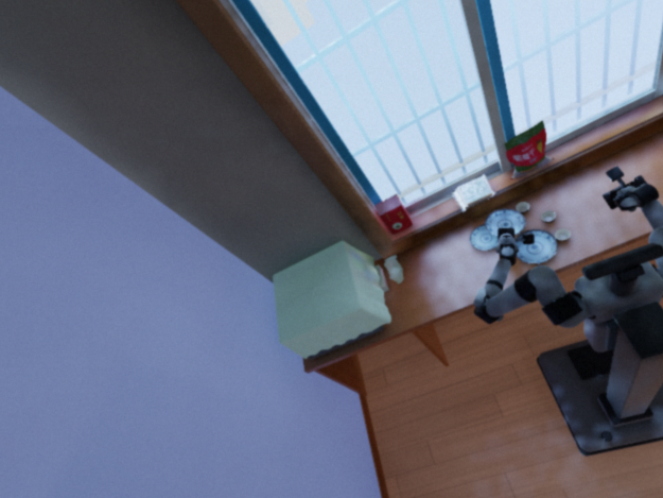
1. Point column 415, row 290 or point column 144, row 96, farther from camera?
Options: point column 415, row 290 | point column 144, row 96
point column 415, row 290
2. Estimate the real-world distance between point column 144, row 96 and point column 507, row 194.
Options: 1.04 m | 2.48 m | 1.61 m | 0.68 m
1.61 m
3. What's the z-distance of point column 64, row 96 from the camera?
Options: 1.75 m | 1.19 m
1.19 m
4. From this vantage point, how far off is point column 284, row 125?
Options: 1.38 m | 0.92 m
1.38 m
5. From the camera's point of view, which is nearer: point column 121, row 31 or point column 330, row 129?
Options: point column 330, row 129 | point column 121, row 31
point column 121, row 31
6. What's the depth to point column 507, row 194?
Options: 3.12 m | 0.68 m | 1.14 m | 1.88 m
1.88 m
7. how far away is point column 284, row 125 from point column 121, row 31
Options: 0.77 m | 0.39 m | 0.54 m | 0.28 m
0.54 m
